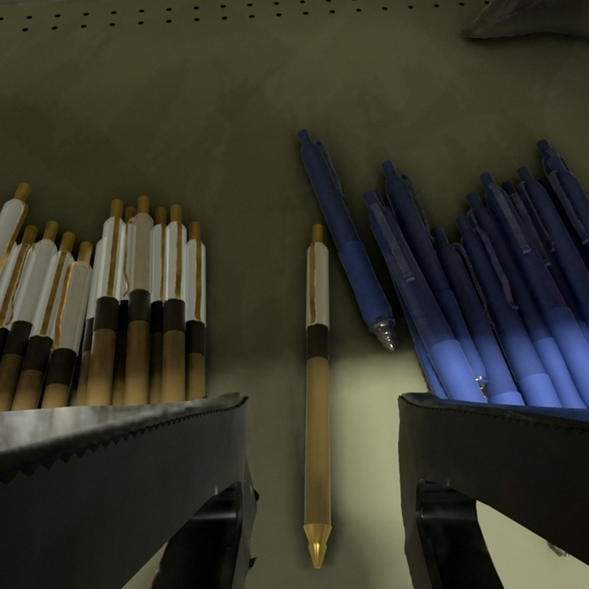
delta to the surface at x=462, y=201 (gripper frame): right: 0.083 m; up: 0.027 m; forward: 0.210 m
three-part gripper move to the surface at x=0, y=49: left: 0.204 m; up: 0.127 m; forward: 0.306 m
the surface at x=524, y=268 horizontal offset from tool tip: right: 0.098 m
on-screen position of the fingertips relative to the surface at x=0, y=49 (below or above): below
